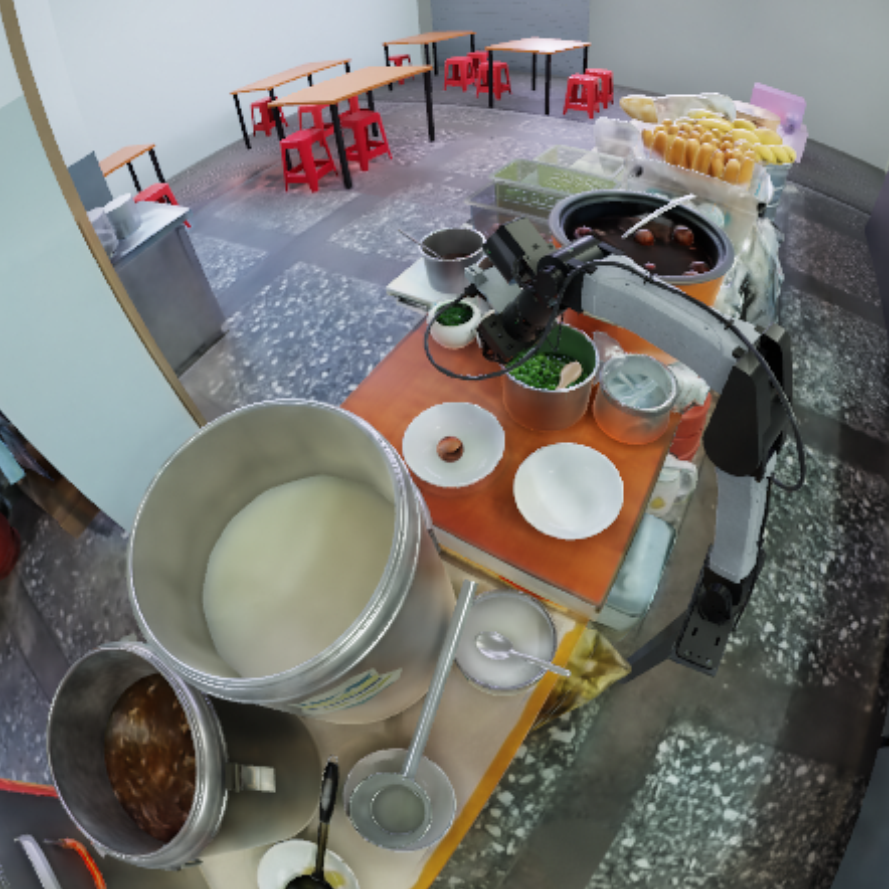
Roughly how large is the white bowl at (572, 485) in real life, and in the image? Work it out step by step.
Real span ~ 17.4 cm
Opposite edges: (513, 490), (623, 490)
Span in the image = 623 - 513 = 110 px
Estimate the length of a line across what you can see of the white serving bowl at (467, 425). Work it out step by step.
Real span ~ 17.4 cm
Opposite edges: (402, 445), (504, 445)
Span in the image = 504 - 402 = 102 px
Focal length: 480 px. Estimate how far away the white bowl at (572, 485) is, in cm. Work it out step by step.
Depth = focal length * real span / span in the image = 480 * 17.4 / 110 = 75.9 cm
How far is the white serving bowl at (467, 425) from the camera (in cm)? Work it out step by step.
Depth = focal length * real span / span in the image = 480 * 17.4 / 102 = 81.9 cm
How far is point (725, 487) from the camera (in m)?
0.480
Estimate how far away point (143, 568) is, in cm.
46.4
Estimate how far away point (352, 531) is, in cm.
66.6
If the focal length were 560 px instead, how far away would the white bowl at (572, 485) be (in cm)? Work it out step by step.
Depth = focal length * real span / span in the image = 560 * 17.4 / 110 = 88.6 cm
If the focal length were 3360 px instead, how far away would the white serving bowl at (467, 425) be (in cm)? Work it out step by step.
Depth = focal length * real span / span in the image = 3360 * 17.4 / 102 = 573.2 cm
